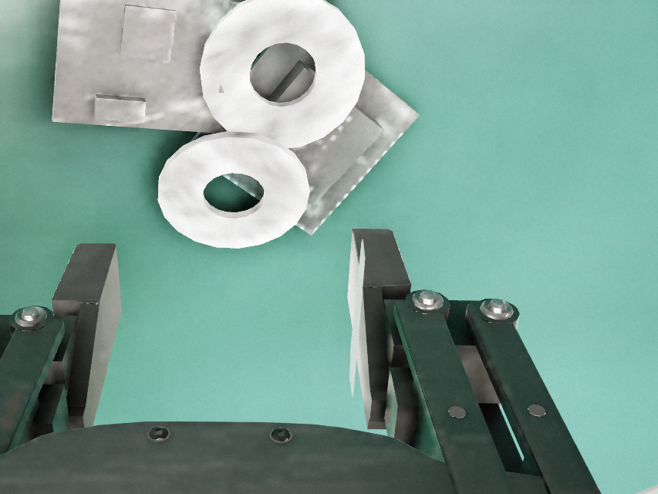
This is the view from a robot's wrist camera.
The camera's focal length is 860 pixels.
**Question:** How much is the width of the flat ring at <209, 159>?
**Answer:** 3.3 centimetres

